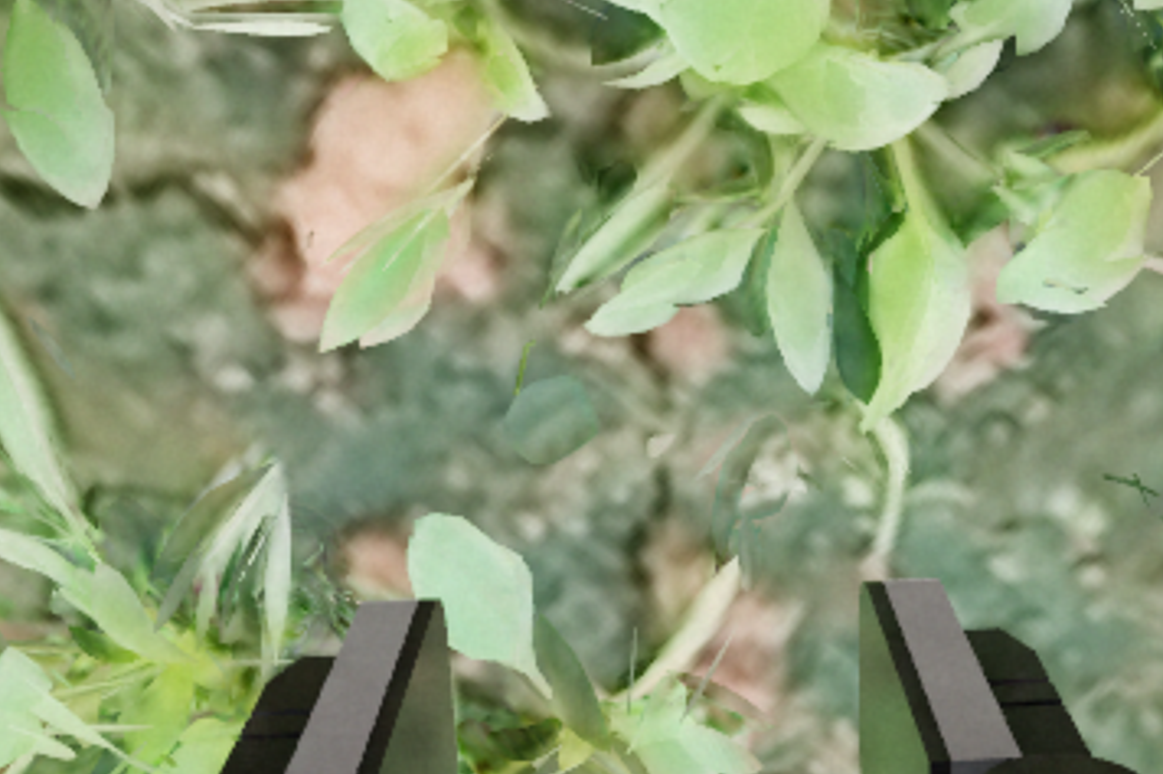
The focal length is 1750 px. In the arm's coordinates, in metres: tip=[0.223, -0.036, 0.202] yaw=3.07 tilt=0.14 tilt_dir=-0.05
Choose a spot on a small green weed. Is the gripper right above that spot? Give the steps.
Small green weed: at (478, 625)
Where the gripper would land: (765, 346)
Error right in the picture ≈ -0.040 m
Error up in the picture ≈ -0.033 m
Picture right, in the arm's axes = (cos(yaw), sin(yaw)) = (cos(3.07), sin(3.07)) = (-0.997, 0.072)
Picture up, in the arm's axes = (-sin(yaw), cos(yaw)) = (-0.072, -0.997)
Move = error right × picture right + error up × picture up = -0.040 × (-0.997, 0.072) + (-0.033) × (-0.072, -0.997) = (0.042, 0.030) m
New position = tip + move = (0.223, -0.036) + (0.042, 0.030) = (0.265, -0.006) m
Distance to move = √(0.042² + 0.030²) = 0.052 m
Lined up (within 0.02 m)? 0.052 ≥ 0.02, so no
